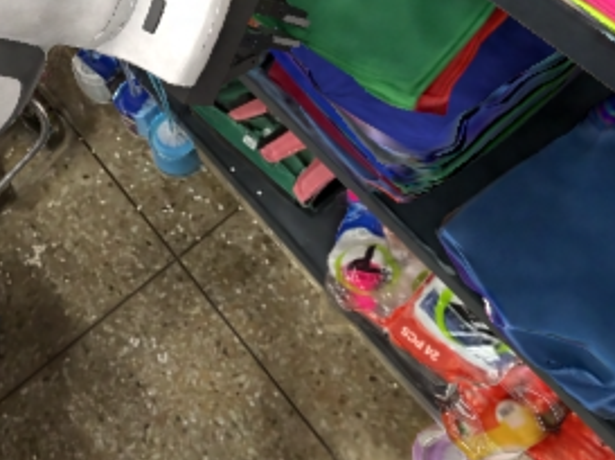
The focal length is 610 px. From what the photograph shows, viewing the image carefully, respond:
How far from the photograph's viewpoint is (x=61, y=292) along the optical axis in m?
1.21

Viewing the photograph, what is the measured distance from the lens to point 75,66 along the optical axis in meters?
1.25

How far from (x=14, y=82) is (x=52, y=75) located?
3.783 ft

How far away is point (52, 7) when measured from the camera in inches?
11.43

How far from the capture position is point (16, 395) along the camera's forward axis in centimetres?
115.2

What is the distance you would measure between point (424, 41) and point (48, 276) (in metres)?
1.00

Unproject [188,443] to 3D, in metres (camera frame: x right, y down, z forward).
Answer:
(-0.232, 0.388, 1.155)

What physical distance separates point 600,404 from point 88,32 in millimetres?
598

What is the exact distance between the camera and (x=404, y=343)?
3.195 ft

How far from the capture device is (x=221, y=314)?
1.22 metres

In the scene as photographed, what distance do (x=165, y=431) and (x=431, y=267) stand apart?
66.5cm

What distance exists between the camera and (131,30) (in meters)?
0.33

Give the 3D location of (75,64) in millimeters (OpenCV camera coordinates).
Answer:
(-522, -370, 1253)

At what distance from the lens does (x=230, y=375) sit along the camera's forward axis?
1191 millimetres

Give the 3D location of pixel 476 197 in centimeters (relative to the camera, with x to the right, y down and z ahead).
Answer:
(17.3, -4.1, 72.9)

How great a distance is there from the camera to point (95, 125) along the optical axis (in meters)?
1.31
